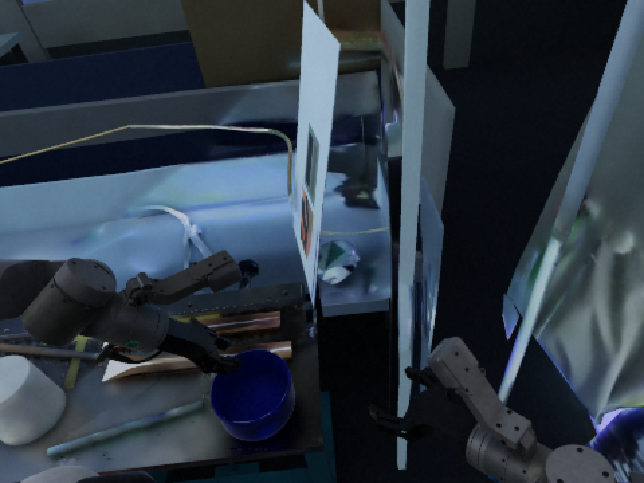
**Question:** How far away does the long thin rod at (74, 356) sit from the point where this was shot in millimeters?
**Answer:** 796 mm

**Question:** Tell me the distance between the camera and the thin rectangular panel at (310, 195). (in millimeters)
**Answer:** 664 mm

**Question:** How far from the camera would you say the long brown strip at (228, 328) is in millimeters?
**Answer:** 800 mm

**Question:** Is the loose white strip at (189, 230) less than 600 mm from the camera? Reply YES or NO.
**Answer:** NO

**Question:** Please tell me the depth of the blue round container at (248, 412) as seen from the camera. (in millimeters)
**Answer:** 689 mm

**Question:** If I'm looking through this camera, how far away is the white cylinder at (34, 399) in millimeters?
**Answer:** 675 mm

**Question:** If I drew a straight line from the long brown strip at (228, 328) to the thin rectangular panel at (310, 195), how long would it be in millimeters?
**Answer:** 300 mm

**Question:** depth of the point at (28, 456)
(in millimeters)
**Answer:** 681 mm

